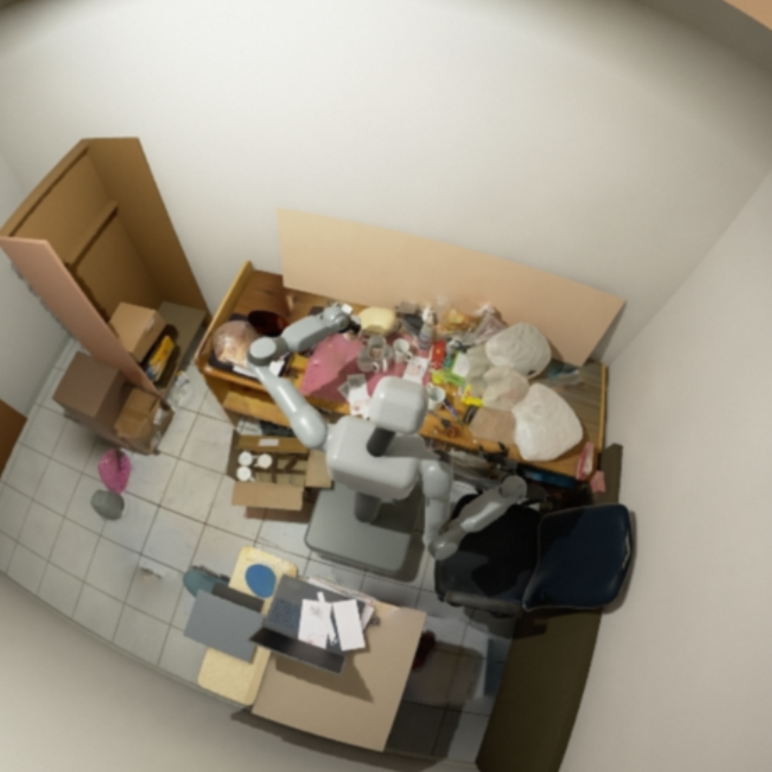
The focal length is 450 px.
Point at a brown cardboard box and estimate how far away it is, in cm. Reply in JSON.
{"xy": [284, 493], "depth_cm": 241.6}
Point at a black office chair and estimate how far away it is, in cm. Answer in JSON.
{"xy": [569, 569], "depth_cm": 172.4}
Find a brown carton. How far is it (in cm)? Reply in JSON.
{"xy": [102, 397], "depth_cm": 241.2}
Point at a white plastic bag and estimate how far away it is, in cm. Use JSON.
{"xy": [542, 429], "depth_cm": 195.9}
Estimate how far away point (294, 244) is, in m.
2.154
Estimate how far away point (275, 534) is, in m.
2.628
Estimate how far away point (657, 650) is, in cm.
111.4
